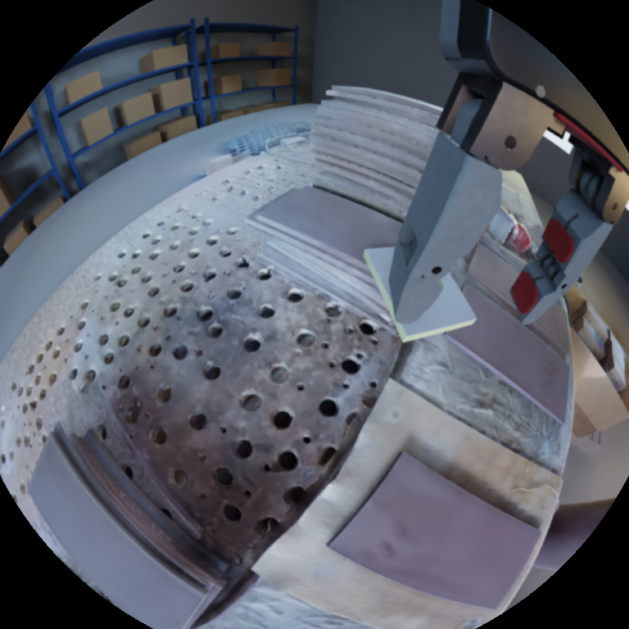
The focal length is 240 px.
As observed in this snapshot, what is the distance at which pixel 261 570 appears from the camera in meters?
0.138

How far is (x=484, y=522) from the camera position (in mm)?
149

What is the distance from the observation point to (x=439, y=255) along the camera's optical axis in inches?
4.30

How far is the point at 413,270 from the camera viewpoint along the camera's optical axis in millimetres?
121

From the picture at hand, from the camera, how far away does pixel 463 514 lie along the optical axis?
15.9cm

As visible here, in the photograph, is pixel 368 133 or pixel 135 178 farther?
pixel 135 178

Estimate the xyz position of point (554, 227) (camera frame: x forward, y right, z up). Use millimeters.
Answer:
(102, 167, 61)

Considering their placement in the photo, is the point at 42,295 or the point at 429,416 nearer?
the point at 429,416

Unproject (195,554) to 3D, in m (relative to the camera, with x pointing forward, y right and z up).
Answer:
(0.156, -0.137, -0.276)

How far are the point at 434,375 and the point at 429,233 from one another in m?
0.217

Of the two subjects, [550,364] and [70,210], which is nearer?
[550,364]

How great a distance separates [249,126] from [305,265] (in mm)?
1266

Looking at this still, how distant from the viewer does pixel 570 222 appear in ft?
0.290

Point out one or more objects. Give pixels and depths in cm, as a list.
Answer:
- stacked flat tile [341, 150]: 33.6 cm
- flat rectangular tile [409, 515]: 16.7 cm

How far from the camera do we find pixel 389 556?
0.465ft

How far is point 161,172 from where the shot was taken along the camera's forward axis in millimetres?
716

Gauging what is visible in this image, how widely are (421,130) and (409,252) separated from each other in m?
0.244

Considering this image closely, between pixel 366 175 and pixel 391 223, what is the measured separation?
0.111m
